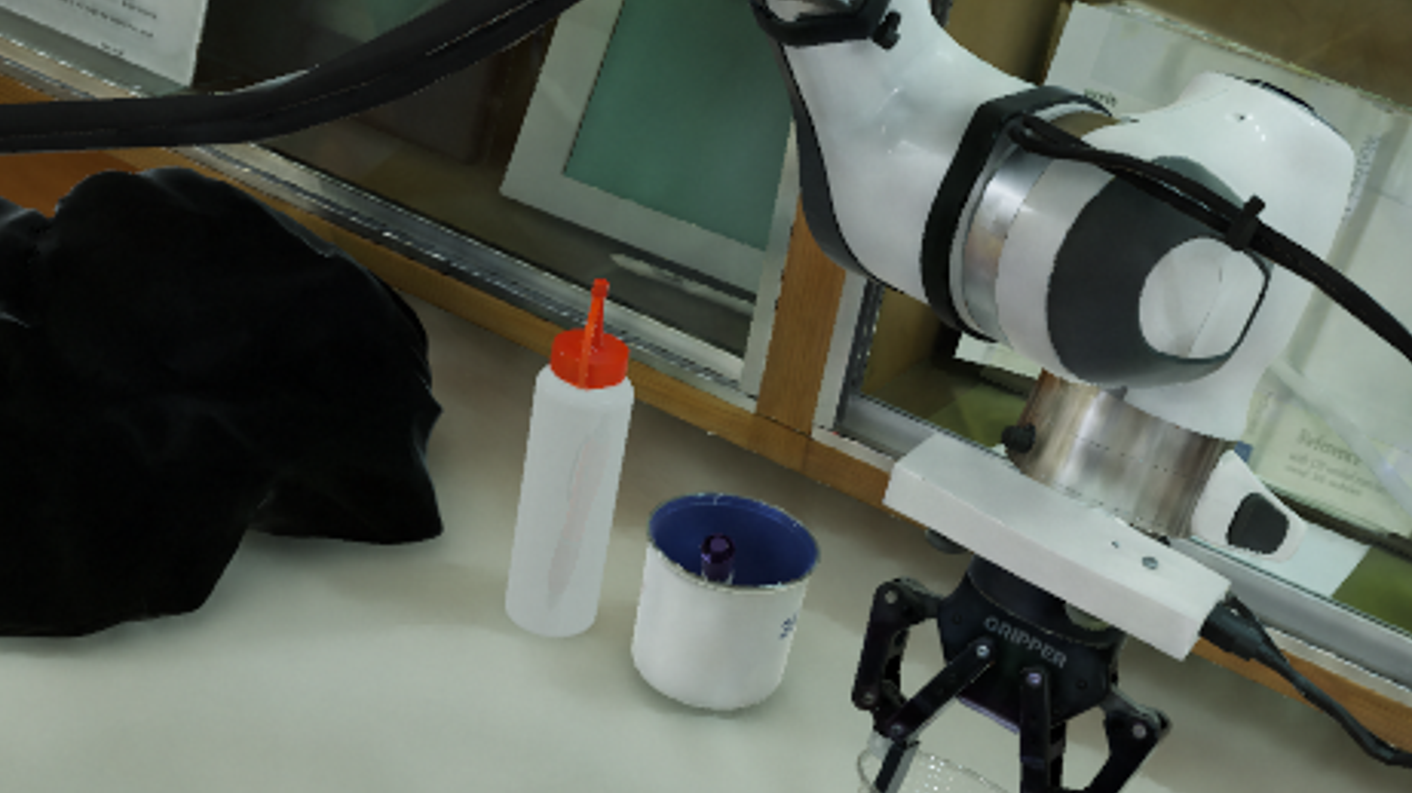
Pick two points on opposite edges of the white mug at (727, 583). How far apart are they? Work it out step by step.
Real size ≈ 12.3 cm
Edges: (713, 707), (738, 496)
Size in pixels = √((738 − 713)² + (707 − 496)²) = 212 px
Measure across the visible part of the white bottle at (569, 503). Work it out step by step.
Real size ≈ 5.1 cm
Edges: (520, 497), (612, 510)
Size in pixels = √((612 − 520)² + (510 − 497)²) = 93 px
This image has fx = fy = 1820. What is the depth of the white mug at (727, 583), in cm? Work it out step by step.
Distance from the camera = focal length × real size / size in pixels = 1820 × 12.3 / 212 = 105.6 cm
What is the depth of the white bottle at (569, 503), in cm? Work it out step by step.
Distance from the camera = focal length × real size / size in pixels = 1820 × 5.1 / 93 = 99.8 cm
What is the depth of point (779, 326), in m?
1.071
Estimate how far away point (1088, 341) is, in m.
0.654
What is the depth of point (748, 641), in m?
0.982
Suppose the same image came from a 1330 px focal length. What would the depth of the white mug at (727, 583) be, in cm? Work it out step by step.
Distance from the camera = focal length × real size / size in pixels = 1330 × 12.3 / 212 = 77.2 cm
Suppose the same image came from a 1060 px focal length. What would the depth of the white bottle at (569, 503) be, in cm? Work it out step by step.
Distance from the camera = focal length × real size / size in pixels = 1060 × 5.1 / 93 = 58.1 cm
